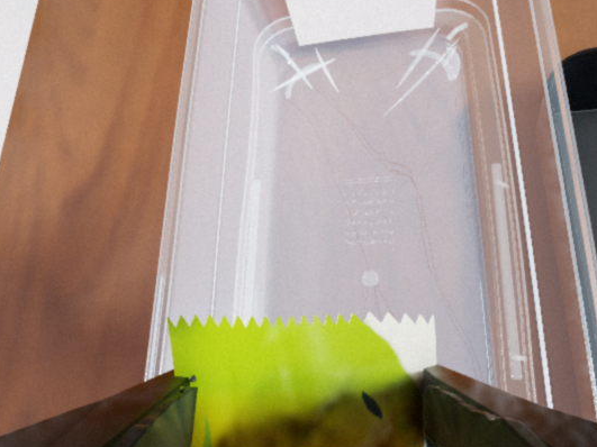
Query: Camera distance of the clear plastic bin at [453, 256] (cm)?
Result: around 22.9 centimeters
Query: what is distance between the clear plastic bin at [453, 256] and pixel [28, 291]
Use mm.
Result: around 266 millimeters
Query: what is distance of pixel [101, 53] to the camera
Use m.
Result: around 0.341 meters
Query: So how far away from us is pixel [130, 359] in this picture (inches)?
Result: around 10.2 inches
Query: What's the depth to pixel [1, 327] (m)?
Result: around 0.284 meters
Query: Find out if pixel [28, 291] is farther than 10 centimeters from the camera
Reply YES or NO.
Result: YES
